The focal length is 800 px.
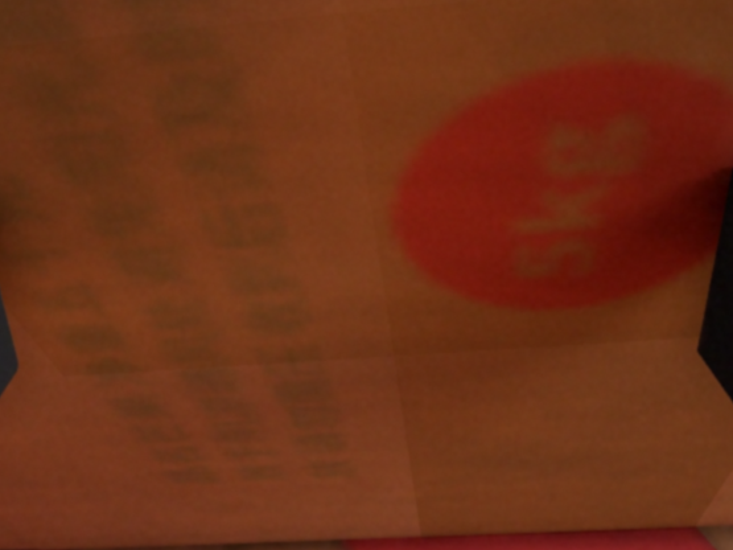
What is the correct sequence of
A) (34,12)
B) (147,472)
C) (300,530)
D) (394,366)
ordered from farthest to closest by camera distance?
1. (300,530)
2. (147,472)
3. (394,366)
4. (34,12)

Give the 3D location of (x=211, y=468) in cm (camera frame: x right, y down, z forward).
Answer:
(-2.5, 3.1, 13.0)

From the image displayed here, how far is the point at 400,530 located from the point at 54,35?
0.120m

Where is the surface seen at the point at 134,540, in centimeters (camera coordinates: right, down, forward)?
(-4.6, 5.3, 16.0)

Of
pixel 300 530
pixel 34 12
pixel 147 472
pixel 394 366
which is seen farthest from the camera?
pixel 300 530

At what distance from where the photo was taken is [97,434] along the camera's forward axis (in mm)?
120

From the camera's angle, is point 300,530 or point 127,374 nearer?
point 127,374

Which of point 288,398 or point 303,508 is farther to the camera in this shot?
point 303,508

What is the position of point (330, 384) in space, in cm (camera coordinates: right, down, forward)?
(-0.5, 1.5, 10.8)

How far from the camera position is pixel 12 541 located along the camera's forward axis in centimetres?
16.0

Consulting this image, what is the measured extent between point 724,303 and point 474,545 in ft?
0.338

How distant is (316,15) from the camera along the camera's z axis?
61mm

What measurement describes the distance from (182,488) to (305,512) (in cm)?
2.4

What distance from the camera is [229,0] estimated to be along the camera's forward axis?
60 mm

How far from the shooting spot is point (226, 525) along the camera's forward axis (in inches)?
6.02

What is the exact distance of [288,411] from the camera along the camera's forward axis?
0.375 ft

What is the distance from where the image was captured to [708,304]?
0.080 meters

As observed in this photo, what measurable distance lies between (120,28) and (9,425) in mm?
76

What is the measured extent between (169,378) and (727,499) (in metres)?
0.101

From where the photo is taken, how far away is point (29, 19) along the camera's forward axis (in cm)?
6.1

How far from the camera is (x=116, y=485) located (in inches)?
5.36
